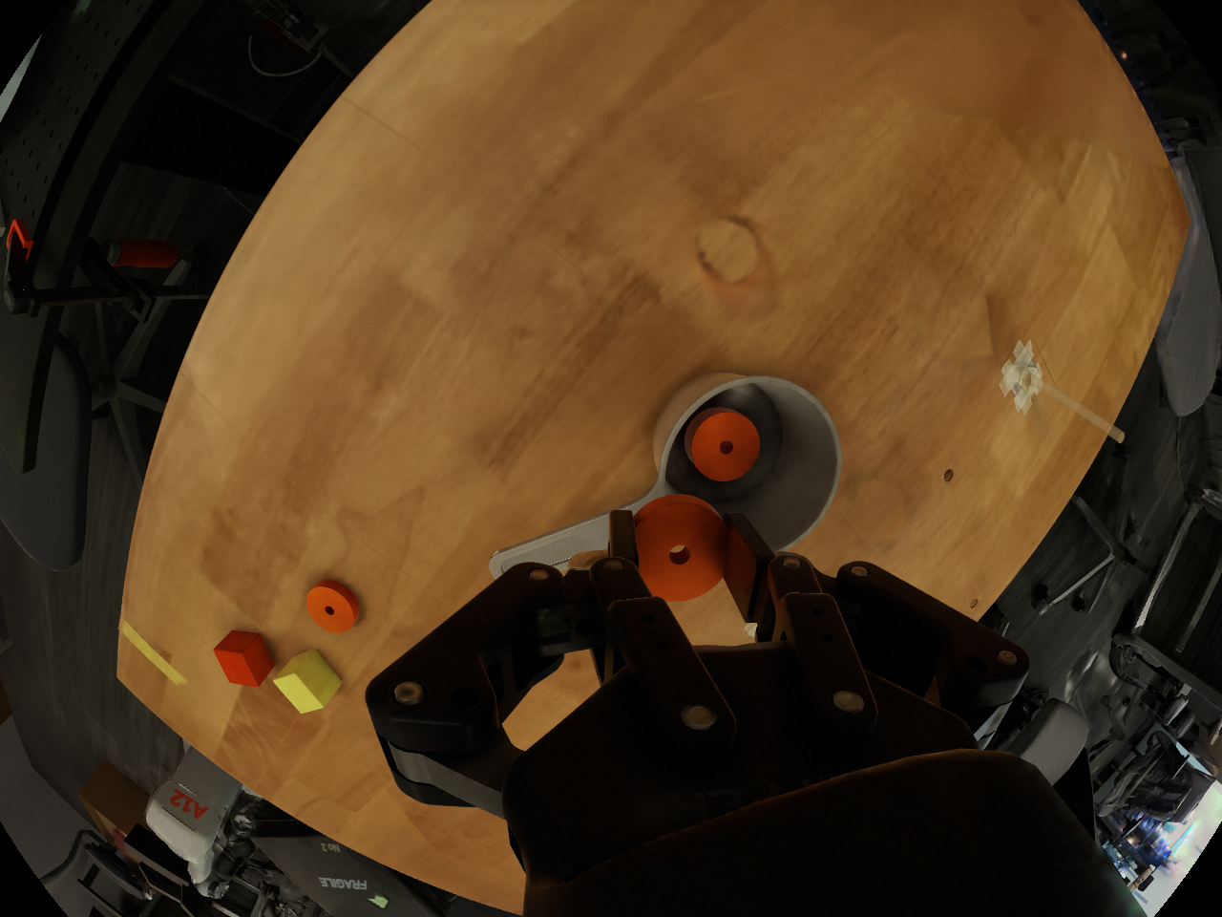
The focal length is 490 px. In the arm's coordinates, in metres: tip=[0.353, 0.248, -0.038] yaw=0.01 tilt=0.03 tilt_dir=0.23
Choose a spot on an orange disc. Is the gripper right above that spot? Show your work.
Orange disc: pixel (742, 429)
Going straight down, the gripper lands at: (658, 494)
Error right in the image ≈ 0.046 m
Error up in the image ≈ 0.022 m
Image right, in the arm's axes = (cos(yaw), sin(yaw)) = (cos(0.01), sin(0.01)) = (1.000, 0.010)
Image up, in the arm's axes = (-sin(yaw), cos(yaw)) = (-0.010, 1.000)
Move = error right × image right + error up × image up = 0.046 × (1.000, 0.010) + 0.022 × (-0.010, 1.000) = (0.046, 0.022) m
Target = tip + move = (0.353, 0.248) + (0.046, 0.022) = (0.399, 0.270) m
Distance to move = √(0.046² + 0.022²) = 0.051 m
Lined up (within 0.02 m)? 0.051 ≥ 0.02, so no
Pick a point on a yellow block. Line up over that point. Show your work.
Yellow block: pixel (302, 683)
Going straight down, the gripper lands at: (658, 494)
Error right in the image ≈ -0.227 m
Error up in the image ≈ -0.159 m
Image right, in the arm's axes = (cos(yaw), sin(yaw)) = (cos(0.01), sin(0.01)) = (1.000, 0.010)
Image up, in the arm's axes = (-sin(yaw), cos(yaw)) = (-0.010, 1.000)
Move = error right × image right + error up × image up = -0.227 × (1.000, 0.010) + (-0.159) × (-0.010, 1.000) = (-0.225, -0.161) m
Target = tip + move = (0.353, 0.248) + (-0.225, -0.161) = (0.128, 0.087) m
Distance to move = √((-0.225)² + (-0.161)²) = 0.277 m
Lined up to begin with (within 0.02 m)? 0.277 ≥ 0.02, so no
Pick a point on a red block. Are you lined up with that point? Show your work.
Red block: pixel (250, 653)
Going straight down, the gripper lands at: (658, 494)
Error right in the image ≈ -0.275 m
Error up in the image ≈ -0.148 m
Image right, in the arm's axes = (cos(yaw), sin(yaw)) = (cos(0.01), sin(0.01)) = (1.000, 0.010)
Image up, in the arm's axes = (-sin(yaw), cos(yaw)) = (-0.010, 1.000)
Move = error right × image right + error up × image up = -0.275 × (1.000, 0.010) + (-0.148) × (-0.010, 1.000) = (-0.274, -0.151) m
Target = tip + move = (0.353, 0.248) + (-0.274, -0.151) = (0.079, 0.097) m
Distance to move = √((-0.274)² + (-0.151)²) = 0.313 m
Lined up (within 0.02 m)? 0.313 ≥ 0.02, so no
